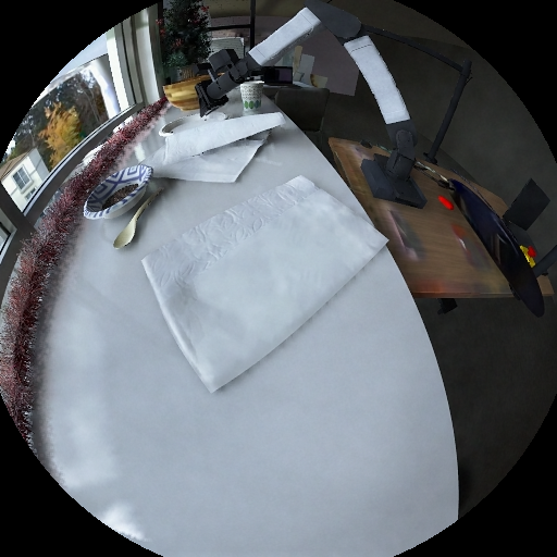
Euclidean distance pixel (158, 355) to the white patterned paper cup at (250, 100):
77.3 cm
distance camera to pixel (235, 123):
36.5 cm
viewer distance to pixel (158, 355):
17.2 cm
range to the white folded paper towel at (182, 155):
36.2 cm
the pale yellow spoon at (123, 238) range from camera:
24.3 cm
